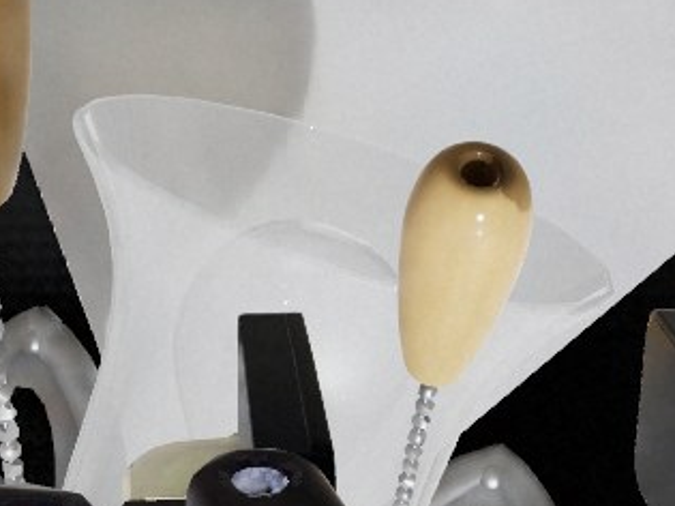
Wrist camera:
For the log: distance between the point at 530,16 and the point at 656,140 (inches)? Just the number. 5.1
For the log: distance between the point at 639,204 and the point at 391,52 (inches)? Just the number. 7.6
For the log: distance between the point at 558,110 and the point at 101,273 (inches)? Just the number. 12.4
Please report the distance between the lens and the point at 656,140. [inches] Just the number. 38.0
